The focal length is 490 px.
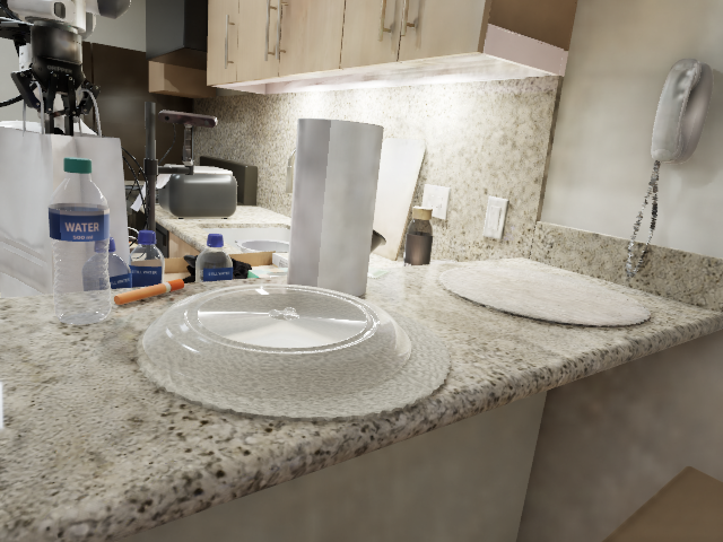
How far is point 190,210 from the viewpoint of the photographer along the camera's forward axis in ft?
6.73

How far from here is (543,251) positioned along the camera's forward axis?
1290 millimetres

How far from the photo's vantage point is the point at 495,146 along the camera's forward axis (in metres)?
1.39

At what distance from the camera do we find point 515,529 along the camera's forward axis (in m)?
1.43

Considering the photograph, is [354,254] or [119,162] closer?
[354,254]

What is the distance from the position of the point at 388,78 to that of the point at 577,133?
0.77m

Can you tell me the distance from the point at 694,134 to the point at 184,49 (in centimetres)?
217.1

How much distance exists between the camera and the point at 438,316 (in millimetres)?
783

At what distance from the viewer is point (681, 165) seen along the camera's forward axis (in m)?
1.04

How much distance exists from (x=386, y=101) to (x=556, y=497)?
4.482ft

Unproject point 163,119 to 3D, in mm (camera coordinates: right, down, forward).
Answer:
(-614, -470, 1529)

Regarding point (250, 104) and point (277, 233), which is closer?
point (277, 233)

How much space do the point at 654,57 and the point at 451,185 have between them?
62.2cm

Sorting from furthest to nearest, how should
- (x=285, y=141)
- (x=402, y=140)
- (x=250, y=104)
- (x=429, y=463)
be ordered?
(x=250, y=104) > (x=285, y=141) > (x=402, y=140) > (x=429, y=463)

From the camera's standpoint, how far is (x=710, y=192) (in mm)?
1003

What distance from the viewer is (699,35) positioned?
1.00m

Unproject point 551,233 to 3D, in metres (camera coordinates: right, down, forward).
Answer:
(0.489, -0.097, 1.268)
